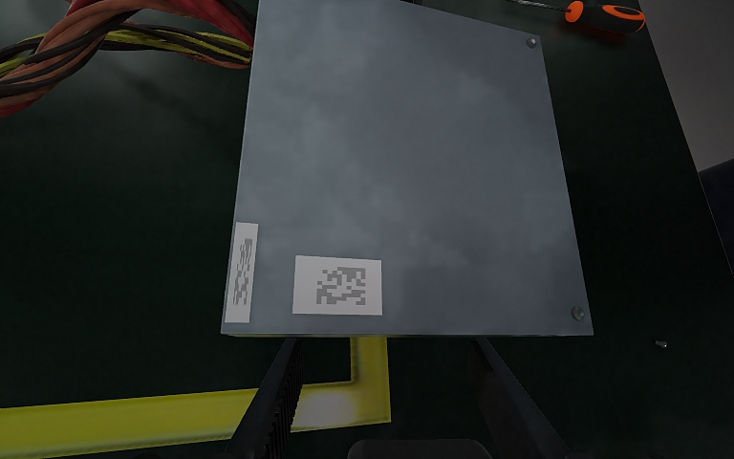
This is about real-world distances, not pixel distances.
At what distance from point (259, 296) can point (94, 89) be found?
0.199 meters

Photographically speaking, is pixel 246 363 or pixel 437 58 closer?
pixel 437 58

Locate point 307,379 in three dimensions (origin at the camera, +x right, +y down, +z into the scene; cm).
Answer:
(-3.4, 8.5, 20.3)

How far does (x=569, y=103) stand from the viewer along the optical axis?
1.084ft

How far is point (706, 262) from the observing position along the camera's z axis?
319 millimetres

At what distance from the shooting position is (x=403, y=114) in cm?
14.9

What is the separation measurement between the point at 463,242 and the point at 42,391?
0.207m

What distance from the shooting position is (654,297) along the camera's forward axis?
290 mm

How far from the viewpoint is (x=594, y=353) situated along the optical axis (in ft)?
0.852

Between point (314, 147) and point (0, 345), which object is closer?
point (314, 147)

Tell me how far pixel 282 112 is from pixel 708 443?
1.218 feet

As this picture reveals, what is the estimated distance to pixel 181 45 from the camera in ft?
0.532

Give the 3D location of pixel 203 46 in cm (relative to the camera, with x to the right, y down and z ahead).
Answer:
(-7.8, -8.7, 17.0)

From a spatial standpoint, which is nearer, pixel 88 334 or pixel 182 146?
pixel 88 334

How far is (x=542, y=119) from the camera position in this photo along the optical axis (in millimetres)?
170

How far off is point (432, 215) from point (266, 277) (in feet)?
0.216

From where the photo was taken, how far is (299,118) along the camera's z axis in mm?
136
